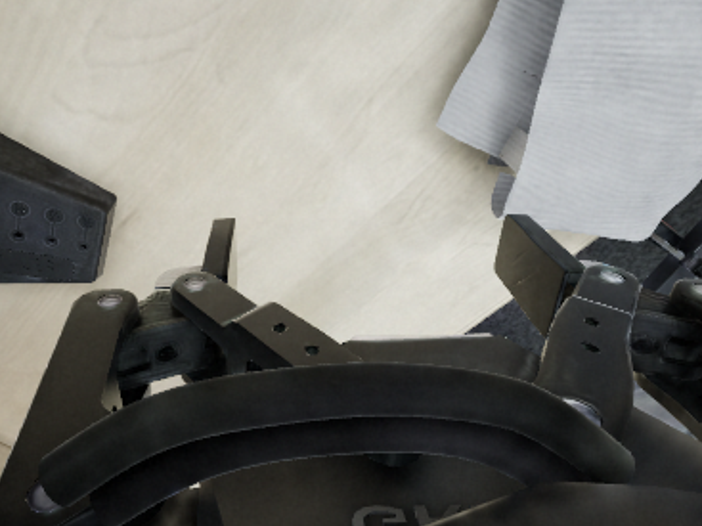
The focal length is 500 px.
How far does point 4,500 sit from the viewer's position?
0.062m

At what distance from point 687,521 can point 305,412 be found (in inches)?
1.21

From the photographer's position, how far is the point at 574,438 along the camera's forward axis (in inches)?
2.07

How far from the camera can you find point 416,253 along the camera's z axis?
303 millimetres

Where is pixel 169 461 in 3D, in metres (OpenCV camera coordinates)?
(-0.017, 0.018, 0.044)

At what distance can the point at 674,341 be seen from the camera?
0.427 ft

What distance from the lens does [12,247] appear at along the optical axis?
242 mm

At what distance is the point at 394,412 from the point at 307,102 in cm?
22.1

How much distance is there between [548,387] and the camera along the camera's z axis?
8.7 cm

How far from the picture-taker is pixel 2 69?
0.702 feet

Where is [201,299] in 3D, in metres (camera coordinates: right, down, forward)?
(-0.034, 0.007, 0.105)

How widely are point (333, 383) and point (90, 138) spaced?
0.248 meters

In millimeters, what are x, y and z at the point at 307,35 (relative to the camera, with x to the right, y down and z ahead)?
(-25, -108, 228)

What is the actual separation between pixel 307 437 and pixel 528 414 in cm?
2.1

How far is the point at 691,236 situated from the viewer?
488mm

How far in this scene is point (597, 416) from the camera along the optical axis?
82 mm
